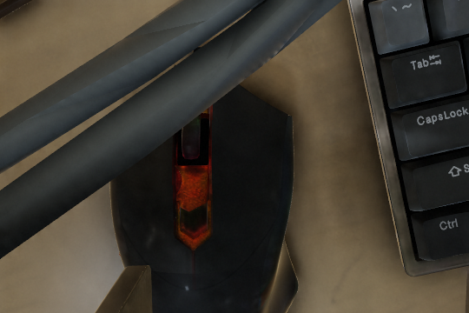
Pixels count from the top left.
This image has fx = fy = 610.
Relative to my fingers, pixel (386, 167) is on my right.
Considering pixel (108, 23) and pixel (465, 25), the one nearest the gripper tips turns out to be pixel (465, 25).
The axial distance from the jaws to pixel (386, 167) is 43 millimeters.
